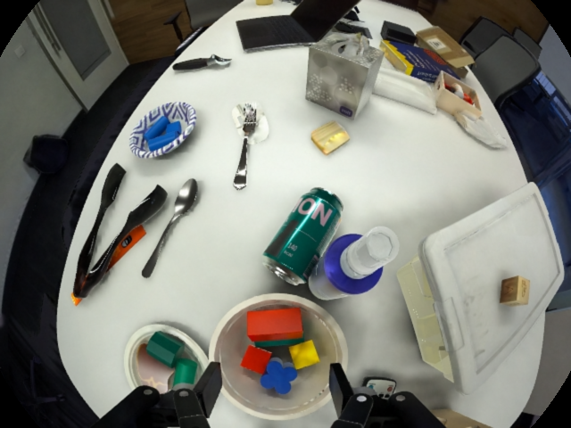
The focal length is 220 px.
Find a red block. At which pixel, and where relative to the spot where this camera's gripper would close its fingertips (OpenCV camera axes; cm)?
(258,331), offset (-2.2, 1.8, 8.9)

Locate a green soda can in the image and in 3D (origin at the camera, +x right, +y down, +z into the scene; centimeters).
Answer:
(302,247), at (1.9, 3.8, 25.1)

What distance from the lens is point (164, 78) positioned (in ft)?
1.674

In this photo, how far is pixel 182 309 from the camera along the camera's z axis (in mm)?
279

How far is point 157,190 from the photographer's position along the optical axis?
12.24 inches

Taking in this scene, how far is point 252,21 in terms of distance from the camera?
65.1cm

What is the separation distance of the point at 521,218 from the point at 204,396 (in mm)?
433

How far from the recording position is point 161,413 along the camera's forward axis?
0.065 meters

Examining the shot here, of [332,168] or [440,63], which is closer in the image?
[332,168]

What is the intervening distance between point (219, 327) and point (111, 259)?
0.796 feet

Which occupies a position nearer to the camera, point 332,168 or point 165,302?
point 165,302

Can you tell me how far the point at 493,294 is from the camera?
17.3cm

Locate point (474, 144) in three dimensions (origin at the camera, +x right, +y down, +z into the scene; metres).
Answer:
(0.487, -0.181, 0.415)

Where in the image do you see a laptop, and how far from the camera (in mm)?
[258,33], 590 mm

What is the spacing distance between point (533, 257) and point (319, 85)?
0.490 metres

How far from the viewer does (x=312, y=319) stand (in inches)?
9.62

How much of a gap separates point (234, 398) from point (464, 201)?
0.498 meters

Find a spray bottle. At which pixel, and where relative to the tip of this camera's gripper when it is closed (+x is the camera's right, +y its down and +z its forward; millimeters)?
[333, 276], offset (43, -59, 38)

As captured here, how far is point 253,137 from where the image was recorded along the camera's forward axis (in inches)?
15.67

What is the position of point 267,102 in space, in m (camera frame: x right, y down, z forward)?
(-0.039, -0.241, 0.442)

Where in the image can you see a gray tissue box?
(338,86)

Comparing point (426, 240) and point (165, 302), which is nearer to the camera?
point (426, 240)
